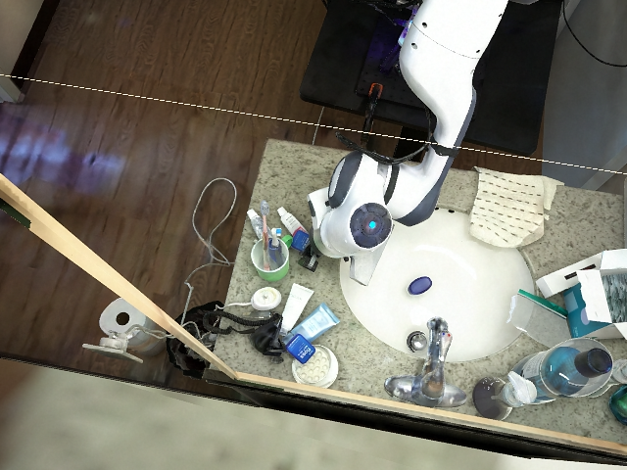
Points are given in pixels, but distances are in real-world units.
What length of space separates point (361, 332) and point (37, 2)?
2.151 meters

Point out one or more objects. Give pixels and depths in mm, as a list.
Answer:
- cream patterned towel (509, 223): 1210 mm
- white tube (290, 316): 1113 mm
- pink toothbrush (265, 261): 1132 mm

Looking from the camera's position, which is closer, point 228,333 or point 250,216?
point 228,333

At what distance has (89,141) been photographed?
226.0 cm

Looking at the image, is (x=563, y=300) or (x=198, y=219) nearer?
(x=563, y=300)

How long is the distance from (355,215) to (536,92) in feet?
2.674

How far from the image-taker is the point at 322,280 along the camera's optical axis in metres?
1.170

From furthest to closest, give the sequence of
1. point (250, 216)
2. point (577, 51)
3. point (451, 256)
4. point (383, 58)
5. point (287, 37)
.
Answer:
1. point (287, 37)
2. point (577, 51)
3. point (383, 58)
4. point (451, 256)
5. point (250, 216)

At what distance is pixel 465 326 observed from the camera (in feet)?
4.161

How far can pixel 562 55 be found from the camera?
2200 mm

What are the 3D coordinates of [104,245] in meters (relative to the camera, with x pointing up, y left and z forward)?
(-0.040, 0.804, 2.101)

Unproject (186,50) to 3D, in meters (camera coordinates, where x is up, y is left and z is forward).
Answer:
(0.818, 0.562, 2.421)

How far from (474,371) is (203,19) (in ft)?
6.691

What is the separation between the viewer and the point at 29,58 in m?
2.368

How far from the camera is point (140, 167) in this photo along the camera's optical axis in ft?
7.275

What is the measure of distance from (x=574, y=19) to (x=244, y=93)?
4.439ft

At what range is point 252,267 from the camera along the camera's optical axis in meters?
1.180

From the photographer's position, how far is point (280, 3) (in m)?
2.513
